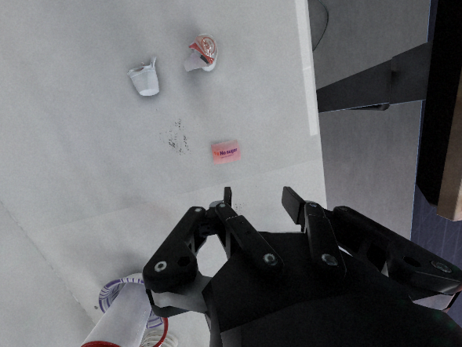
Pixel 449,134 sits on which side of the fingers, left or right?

To bring the tool in line with pixel 449,134, nudge it right.

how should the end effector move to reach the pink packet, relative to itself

The three-part move needed to put the fingertips on the pink packet is 29 millimeters left, 29 millimeters up and 98 millimeters forward.

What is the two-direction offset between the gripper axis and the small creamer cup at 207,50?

To center the small creamer cup at 207,50 on the tool axis, the gripper moves 56 millimeters left and 159 millimeters up.

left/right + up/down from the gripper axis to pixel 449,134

The sideways and vertical offset from the gripper's axis to pixel 449,134 is 400 millimeters right and 52 millimeters up.

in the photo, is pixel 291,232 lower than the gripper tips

Yes.

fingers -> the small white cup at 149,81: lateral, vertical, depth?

In gripper coordinates, the offset from the fingertips to the small white cup at 149,81 is 138 millimeters left, 128 millimeters up and 84 millimeters forward.

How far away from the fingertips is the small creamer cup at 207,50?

The small creamer cup at 207,50 is located 183 millimeters from the end effector's fingertips.

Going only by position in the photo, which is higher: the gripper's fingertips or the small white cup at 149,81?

In the photo, the small white cup at 149,81 appears higher than the gripper's fingertips.

